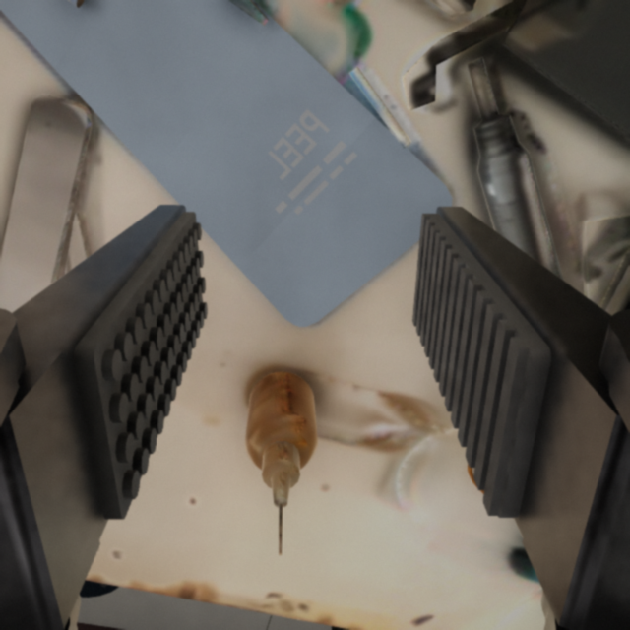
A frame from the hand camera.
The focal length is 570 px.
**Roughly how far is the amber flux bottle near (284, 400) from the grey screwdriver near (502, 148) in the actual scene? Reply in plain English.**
Just about 4.1 in.

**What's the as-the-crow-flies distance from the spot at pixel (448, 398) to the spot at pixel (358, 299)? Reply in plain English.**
Around 4.7 in, point to point.

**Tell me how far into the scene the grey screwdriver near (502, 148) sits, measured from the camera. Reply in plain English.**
The depth is 6.7 in.

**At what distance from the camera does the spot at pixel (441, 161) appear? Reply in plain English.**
Roughly 7.2 in from the viewpoint.

